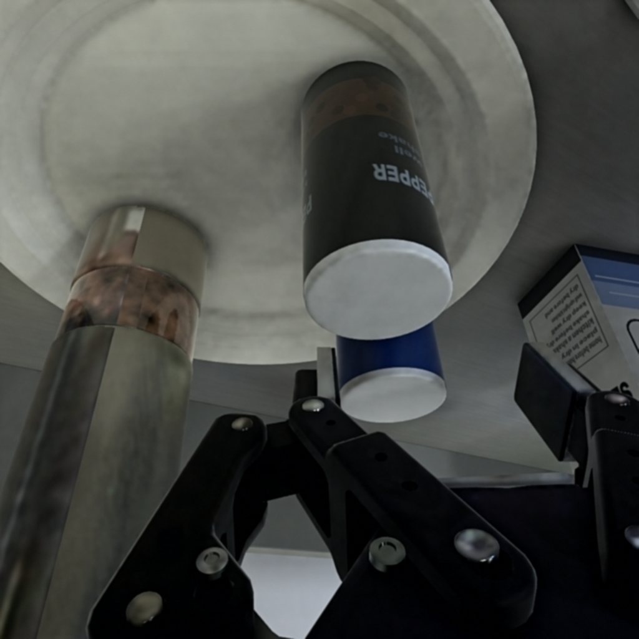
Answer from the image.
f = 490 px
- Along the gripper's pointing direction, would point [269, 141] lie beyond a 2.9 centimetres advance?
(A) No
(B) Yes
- (B)
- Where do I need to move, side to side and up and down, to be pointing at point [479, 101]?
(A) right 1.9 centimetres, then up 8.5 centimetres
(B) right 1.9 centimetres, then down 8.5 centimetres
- (A)
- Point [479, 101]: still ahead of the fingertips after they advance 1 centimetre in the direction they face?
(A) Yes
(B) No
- (A)
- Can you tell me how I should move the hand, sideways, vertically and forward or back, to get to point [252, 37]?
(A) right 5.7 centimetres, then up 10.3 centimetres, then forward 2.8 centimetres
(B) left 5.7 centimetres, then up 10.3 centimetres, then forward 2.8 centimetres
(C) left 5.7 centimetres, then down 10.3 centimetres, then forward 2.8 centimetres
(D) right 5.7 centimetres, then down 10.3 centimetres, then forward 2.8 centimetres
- (B)
